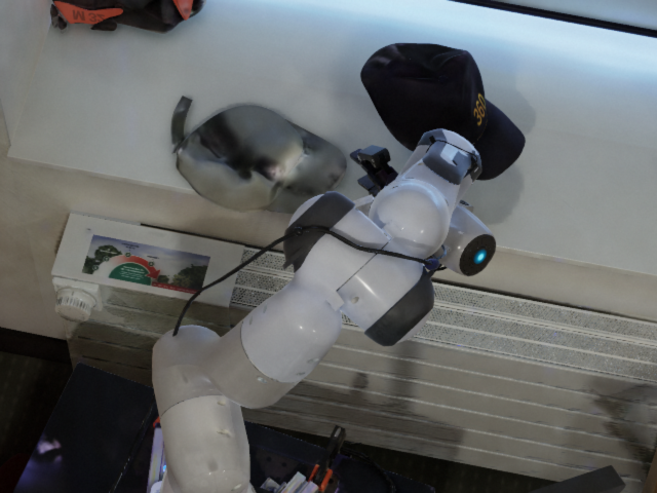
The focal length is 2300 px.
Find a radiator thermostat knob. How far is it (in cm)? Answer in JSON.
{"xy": [71, 301], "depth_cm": 380.6}
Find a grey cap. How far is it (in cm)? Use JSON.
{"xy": [229, 146], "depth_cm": 372.1}
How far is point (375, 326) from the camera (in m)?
2.927
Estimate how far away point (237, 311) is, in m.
3.806
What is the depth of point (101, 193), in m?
3.808
